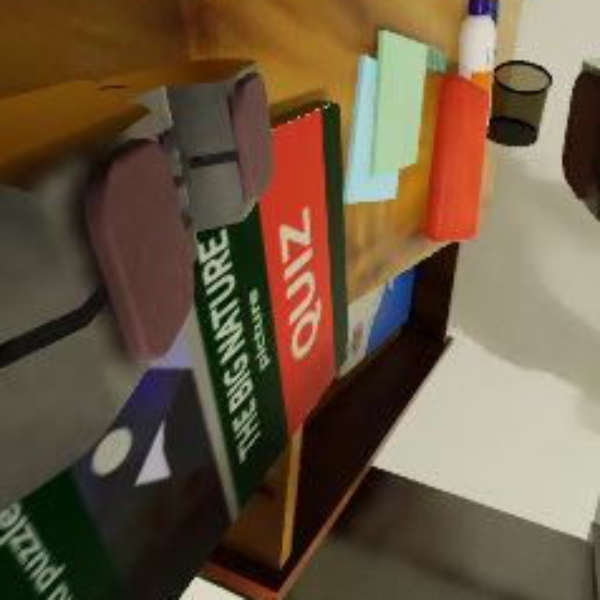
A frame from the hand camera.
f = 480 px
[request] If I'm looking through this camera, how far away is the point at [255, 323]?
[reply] 23.6cm
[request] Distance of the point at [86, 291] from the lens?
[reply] 6.3cm
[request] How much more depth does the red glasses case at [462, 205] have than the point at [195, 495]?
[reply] 23.6cm
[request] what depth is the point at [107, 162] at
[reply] 6.3cm
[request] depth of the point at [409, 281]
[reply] 87.4cm
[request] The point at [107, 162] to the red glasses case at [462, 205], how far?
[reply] 45.5cm
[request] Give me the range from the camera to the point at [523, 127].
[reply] 59.3cm
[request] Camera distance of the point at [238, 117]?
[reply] 11.1cm
